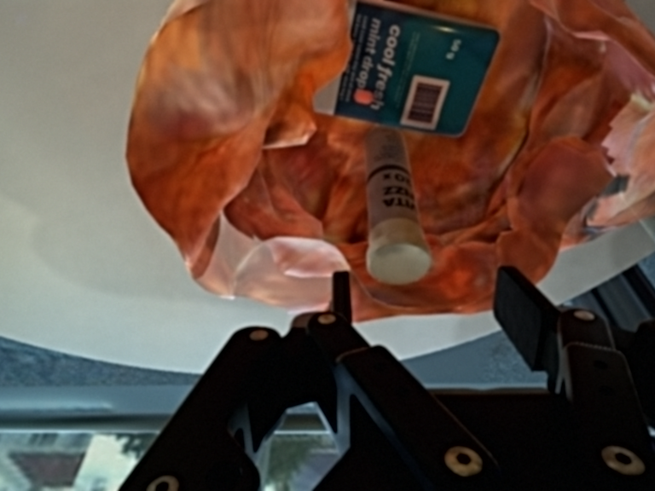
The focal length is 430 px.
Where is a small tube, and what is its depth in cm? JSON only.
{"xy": [389, 170], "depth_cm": 24.9}
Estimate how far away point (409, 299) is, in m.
0.229
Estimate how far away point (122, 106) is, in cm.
28.6
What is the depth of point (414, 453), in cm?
7.2
